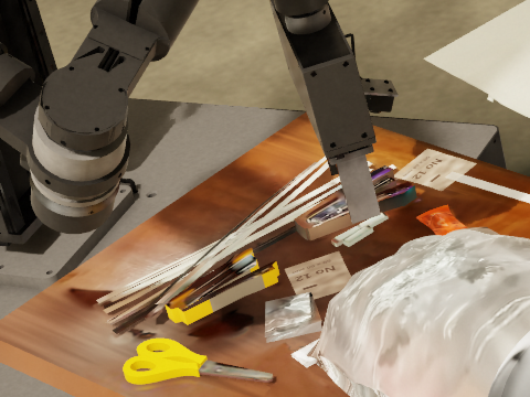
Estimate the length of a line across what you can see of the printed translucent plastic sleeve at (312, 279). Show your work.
True size: about 5.0 cm
Opposite edges: (292, 286), (347, 268)
Size in pixels = sqrt((347 - 292)^2 + (286 - 268)^2) = 58 px
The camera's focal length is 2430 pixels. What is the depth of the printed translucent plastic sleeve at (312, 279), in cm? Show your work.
Distance = focal length * true size / size in pixels = 2430 * 5.0 / 58 = 209.5 cm
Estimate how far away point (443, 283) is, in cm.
192.6
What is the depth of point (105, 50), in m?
1.81
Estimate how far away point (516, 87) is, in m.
2.66
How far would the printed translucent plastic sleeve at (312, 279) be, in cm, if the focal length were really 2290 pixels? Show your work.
Distance = focal length * true size / size in pixels = 2290 * 5.0 / 58 = 197.4 cm
